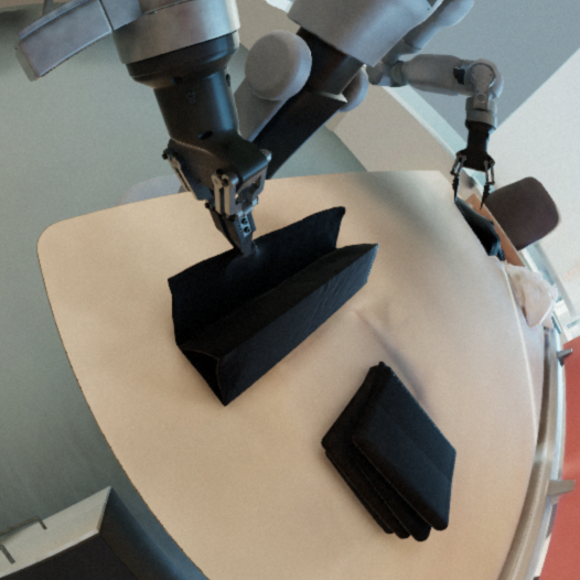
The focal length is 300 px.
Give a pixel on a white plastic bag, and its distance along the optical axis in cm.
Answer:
(541,296), 96.0 cm

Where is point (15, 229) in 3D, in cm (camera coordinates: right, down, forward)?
(-107.9, -22.8, 83.9)

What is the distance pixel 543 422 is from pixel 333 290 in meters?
0.90

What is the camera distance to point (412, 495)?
0.24m

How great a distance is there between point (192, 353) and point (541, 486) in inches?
33.84

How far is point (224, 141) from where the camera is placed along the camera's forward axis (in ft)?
0.57

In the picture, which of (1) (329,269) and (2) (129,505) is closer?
(1) (329,269)

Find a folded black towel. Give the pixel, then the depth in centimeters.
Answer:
[390, 429], 30.1 centimeters

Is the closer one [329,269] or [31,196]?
[329,269]

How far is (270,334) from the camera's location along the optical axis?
279mm

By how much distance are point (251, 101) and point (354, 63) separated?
0.728 feet

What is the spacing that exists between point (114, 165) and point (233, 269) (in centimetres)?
135.9

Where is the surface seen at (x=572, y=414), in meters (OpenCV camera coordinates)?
(0.875, 0.392, 0.598)

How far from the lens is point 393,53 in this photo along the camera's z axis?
0.64 metres

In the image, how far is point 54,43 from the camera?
7.0 cm

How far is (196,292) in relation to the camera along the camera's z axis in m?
0.28

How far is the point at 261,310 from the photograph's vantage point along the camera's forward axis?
306mm

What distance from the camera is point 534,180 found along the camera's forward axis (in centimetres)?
114.4
